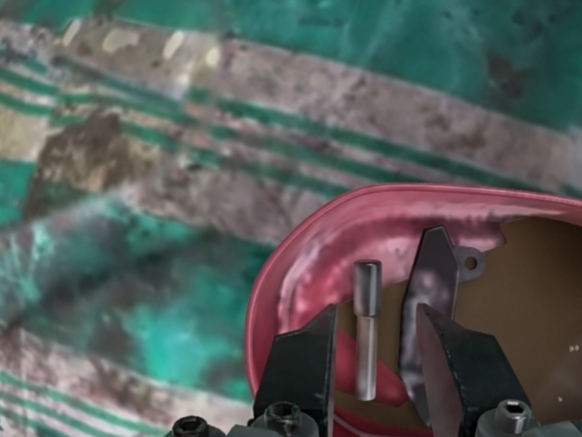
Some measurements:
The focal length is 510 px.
Question: depth from camera for the stepped metal cylinder located at (366, 384)
Give it in millimeters. Digits only.
Answer: 211

Question: Which sits further from the lens, the surface at (559, 202) or the surface at (395, 337)?
Answer: surface at (395, 337)

Question: What's the distance to the surface at (252, 383) from the camera position? Give it in millimeters. Digits only.
Answer: 189

Question: Less than 500 millimeters between the lens and the surface at (347, 375)? Return a boolean.
Answer: true

Question: distance from camera to the surface at (448, 247)? Give it in millimeters. Digits only.
Answer: 211

Question: How far does the camera sit from the surface at (326, 294)? Give it in millimeters. Digits only.
Answer: 223

Question: I need to know: is the surface at (566, 374) over 340 millimeters from the camera? Return a boolean.
Answer: false

